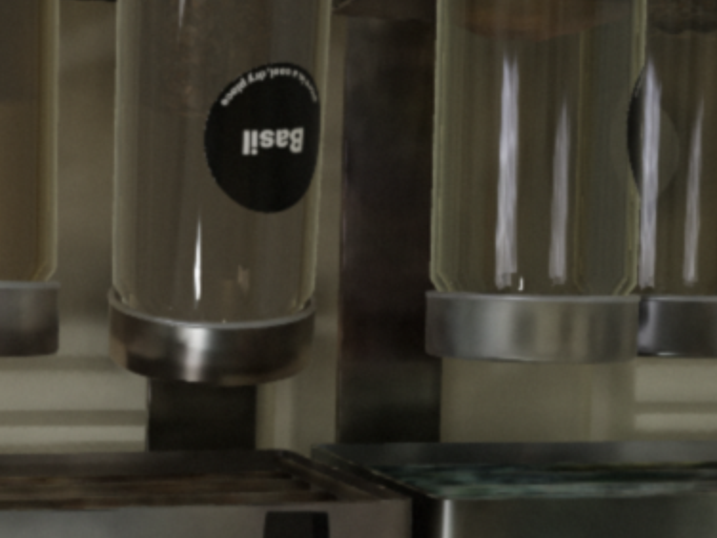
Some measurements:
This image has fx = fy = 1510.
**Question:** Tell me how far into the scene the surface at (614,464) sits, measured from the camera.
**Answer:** The surface at (614,464) has a depth from the camera of 37.1 centimetres.

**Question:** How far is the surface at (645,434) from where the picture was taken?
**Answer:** As far as I can tell, the surface at (645,434) is 38.4 centimetres from the camera.

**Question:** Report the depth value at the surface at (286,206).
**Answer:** Along the camera's viewing axis, the surface at (286,206) is 30.0 centimetres out.

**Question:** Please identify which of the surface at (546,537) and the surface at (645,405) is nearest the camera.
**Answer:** When the surface at (546,537) and the surface at (645,405) are compared by distance to the camera, the closer is the surface at (546,537).

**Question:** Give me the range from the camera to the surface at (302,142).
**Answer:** The distance between the lens and the surface at (302,142) is 30.0 centimetres.

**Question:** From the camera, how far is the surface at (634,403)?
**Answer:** The range from the camera to the surface at (634,403) is 38.3 centimetres.

